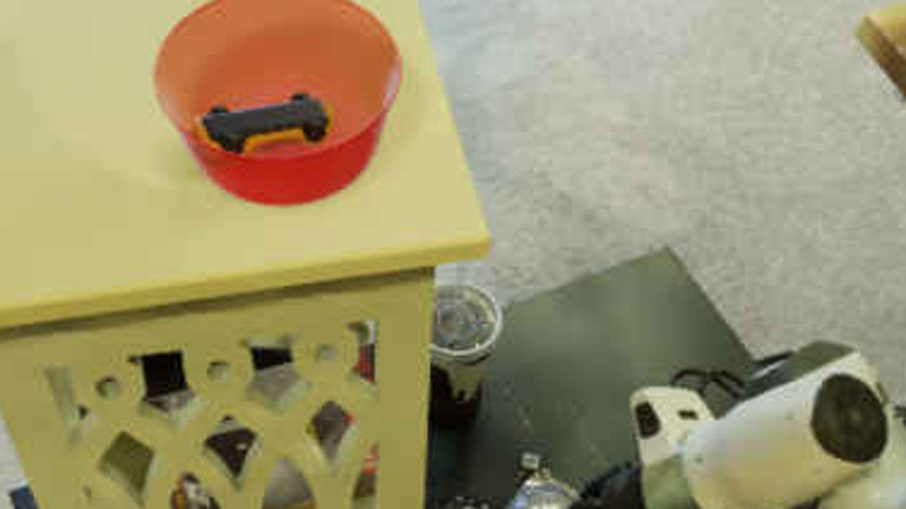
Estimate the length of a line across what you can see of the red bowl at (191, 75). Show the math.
Physical span ≈ 11.8 cm
Edges: (158, 51), (384, 130)
Span in the image = √((384 - 158)² + (130 - 51)²) = 239 px
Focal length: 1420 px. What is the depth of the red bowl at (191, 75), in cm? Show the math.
Distance = focal length · physical span / span in the image = 1420 · 11.8 / 239 = 70.1 cm
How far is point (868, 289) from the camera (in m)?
2.107
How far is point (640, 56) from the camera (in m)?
2.385
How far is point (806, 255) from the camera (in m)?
2.144
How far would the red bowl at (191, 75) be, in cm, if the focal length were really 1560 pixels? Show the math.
Distance = focal length · physical span / span in the image = 1560 · 11.8 / 239 = 77.0 cm
